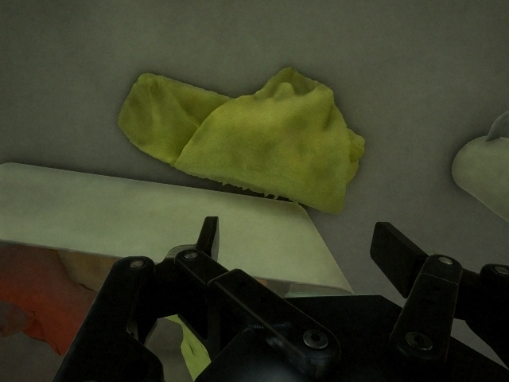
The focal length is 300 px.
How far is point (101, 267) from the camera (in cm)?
31.4
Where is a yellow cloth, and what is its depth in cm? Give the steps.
Position in the image: (320, 149)
Edge pixels: (129, 93), (363, 154)
Apparent size = sqrt((363 - 129)**2 + (154 - 93)**2) = 242 px
Actual size ~ 24.2 cm
Distance = focal length * actual size / apparent size = 300 * 24.2 / 242 = 30.0 cm
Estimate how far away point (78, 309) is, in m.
0.32
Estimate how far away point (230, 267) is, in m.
0.21
